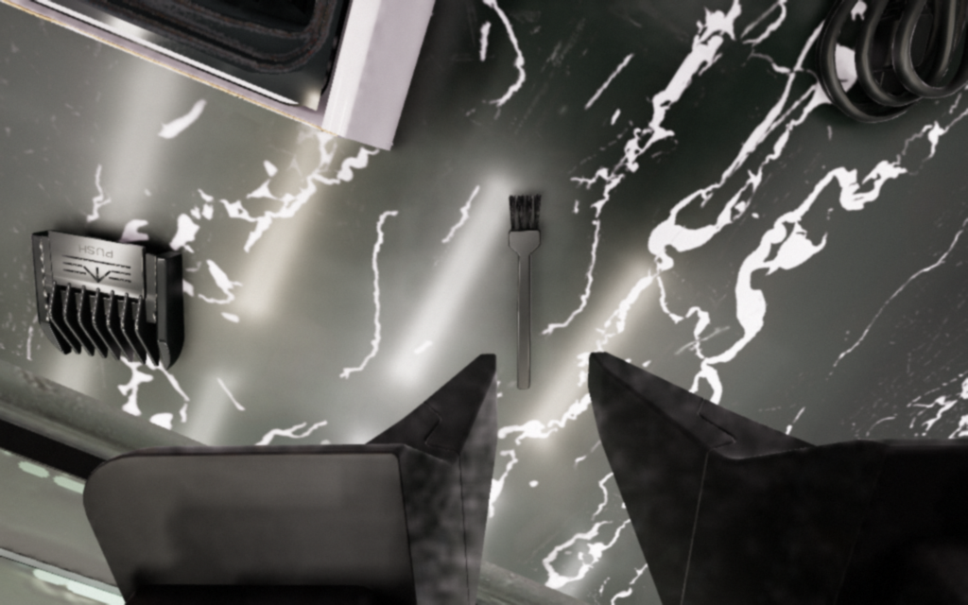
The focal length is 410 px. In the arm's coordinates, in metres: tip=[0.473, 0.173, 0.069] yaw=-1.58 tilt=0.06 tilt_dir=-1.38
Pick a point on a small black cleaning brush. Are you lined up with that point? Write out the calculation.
Small black cleaning brush: pixel (529, 243)
Going straight down, the gripper lands at: (518, 301)
Offset right in the picture ≈ 0.005 m
Offset up in the picture ≈ 0.023 m
Picture right, in the arm's axes = (cos(yaw), sin(yaw)) = (cos(-1.58), sin(-1.58)) = (-0.009, -1.000)
Picture up, in the arm's axes = (-sin(yaw), cos(yaw)) = (1.000, -0.009)
Move = offset right × picture right + offset up × picture up = 0.005 × (-0.009, -1.000) + 0.023 × (1.000, -0.009) = (0.023, -0.005) m
Target = tip + move = (0.473, 0.173) + (0.023, -0.005) = (0.496, 0.168) m
Length of the move = √(0.023² + (-0.005)²) = 0.024 m
Lined up (within 0.02 m)? 0.024 ≥ 0.02, so no
